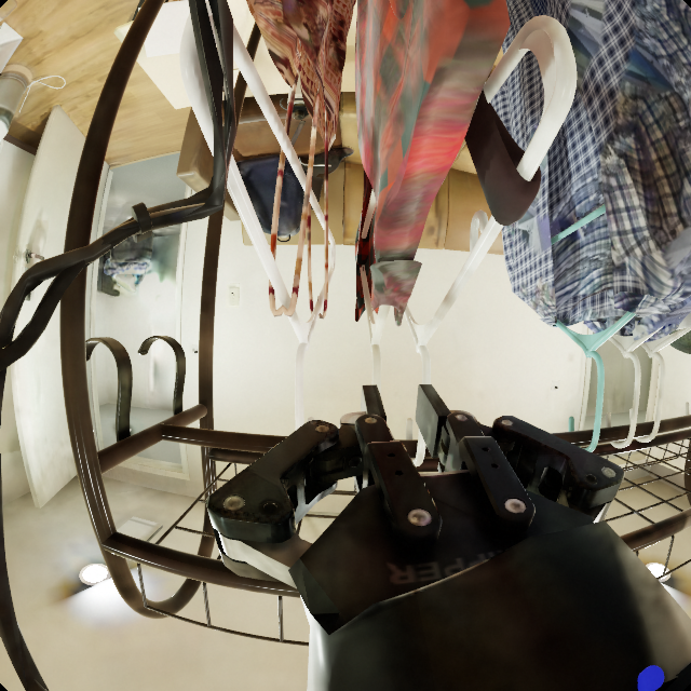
> Which direction along each gripper axis, and how far, to get the fingertips on the teal plastic hanger located at [590, 344]? Use a full sentence.
In the end effector's own frame, reaching the teal plastic hanger located at [590, 344] takes a move of 8.3 inches to the right, 0.3 inches up and 3.5 inches forward.
> Estimate the camera's range to the clothes rack located at [70, 311]. Use a full sentence.
The depth of the clothes rack located at [70, 311] is 6.3 inches.
> What is the lateral distance, with direction, from the gripper tips to the clothes rack located at [70, 311]? Use a full sentence.
I need to move sideways to line up with the clothes rack located at [70, 311], and the move is 7.8 inches to the left.
> The patterned garment located at [284, 23] is on the left or the right of the end effector? Use a full sentence.
Measured against the claw, the patterned garment located at [284, 23] lies left.
> Side offset from my fingertips to point [380, 299]? Use a full sentence.
Lining my fingers up with point [380, 299] takes a sideways move of 0.3 inches to the left.
> How far are the pincers' tips from point [272, 278]? Tell me briefly.
The distance from the fingertips to point [272, 278] is 3.7 inches.
> What move in the plane normal to the approach direction makes the tool tip face point [568, 254] head-on? Use a full sentence.
Depth aside, aligning with point [568, 254] needs a move of 9.6 inches to the right and 3.7 inches up.
> What's the approach-axis offset to the patterned garment located at [284, 23] from the fingertips? Use a full sentence.
Measured along the approach axis, the fingertips are short of the patterned garment located at [284, 23] by 3.8 inches.
